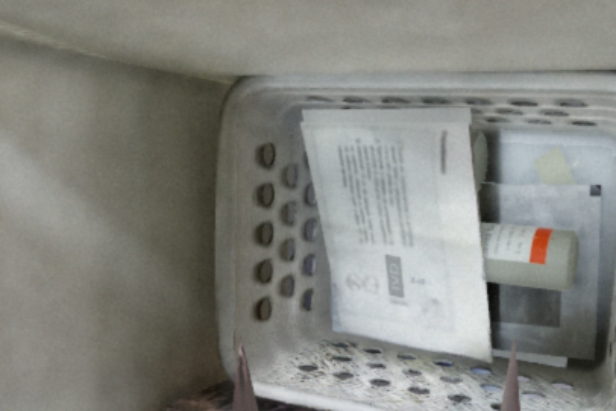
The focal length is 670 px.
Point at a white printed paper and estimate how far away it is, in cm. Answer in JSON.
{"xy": [375, 240], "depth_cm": 27.6}
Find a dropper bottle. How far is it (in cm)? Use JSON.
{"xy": [551, 254], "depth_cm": 24.5}
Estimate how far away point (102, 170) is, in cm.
22.3
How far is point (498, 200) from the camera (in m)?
0.28
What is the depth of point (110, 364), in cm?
23.4
